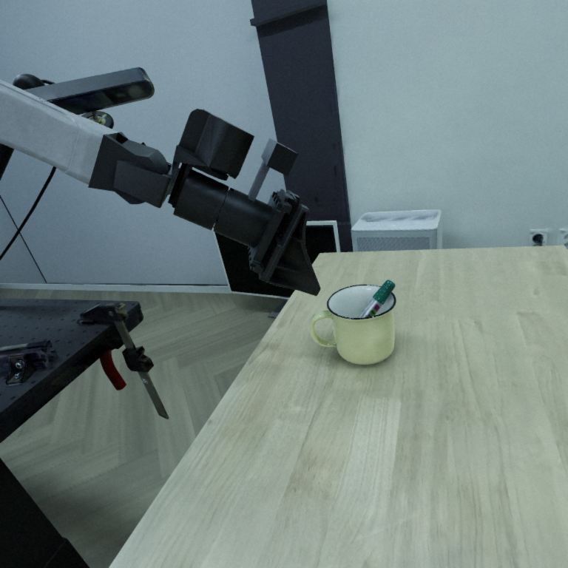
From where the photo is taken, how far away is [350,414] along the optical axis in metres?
0.445

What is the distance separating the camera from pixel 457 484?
346mm

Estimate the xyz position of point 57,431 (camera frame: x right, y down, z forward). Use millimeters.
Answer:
(-967, 629, 1544)

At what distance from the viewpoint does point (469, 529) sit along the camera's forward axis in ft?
1.019

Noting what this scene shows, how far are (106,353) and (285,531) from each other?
47.4cm

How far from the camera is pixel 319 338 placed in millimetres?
542

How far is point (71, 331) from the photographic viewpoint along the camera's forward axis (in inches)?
24.57

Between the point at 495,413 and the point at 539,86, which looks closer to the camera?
the point at 495,413

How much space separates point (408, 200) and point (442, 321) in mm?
1289

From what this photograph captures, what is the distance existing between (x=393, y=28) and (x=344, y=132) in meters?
0.425

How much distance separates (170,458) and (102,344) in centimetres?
88.6

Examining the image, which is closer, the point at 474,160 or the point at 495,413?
the point at 495,413

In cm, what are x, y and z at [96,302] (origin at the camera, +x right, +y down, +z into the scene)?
(-37.2, 3.6, 71.9)

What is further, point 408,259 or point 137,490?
point 137,490

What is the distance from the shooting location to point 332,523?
0.336 metres

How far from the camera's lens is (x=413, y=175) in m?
1.672

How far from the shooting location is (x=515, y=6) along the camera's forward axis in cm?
128.4

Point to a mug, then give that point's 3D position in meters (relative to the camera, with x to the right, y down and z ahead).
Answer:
(347, 305), at (0.099, 0.033, 0.559)
